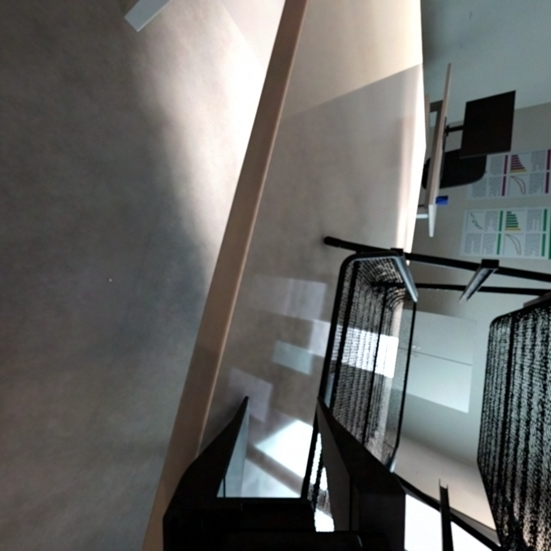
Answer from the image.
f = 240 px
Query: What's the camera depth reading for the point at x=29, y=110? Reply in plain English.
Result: It's 58.3 cm away.
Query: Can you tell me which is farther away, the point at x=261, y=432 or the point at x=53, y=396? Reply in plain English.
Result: Farther: the point at x=53, y=396
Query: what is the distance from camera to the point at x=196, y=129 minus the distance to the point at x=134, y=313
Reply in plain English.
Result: About 12.7 cm further away.
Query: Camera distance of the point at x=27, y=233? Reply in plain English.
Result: The depth is 60.0 cm.
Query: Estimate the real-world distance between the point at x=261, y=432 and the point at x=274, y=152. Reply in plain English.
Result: Approximately 22.9 cm.
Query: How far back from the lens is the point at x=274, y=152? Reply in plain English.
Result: It's 18.3 cm away.
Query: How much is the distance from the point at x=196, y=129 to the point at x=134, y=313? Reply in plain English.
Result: Around 74.3 cm, point to point.
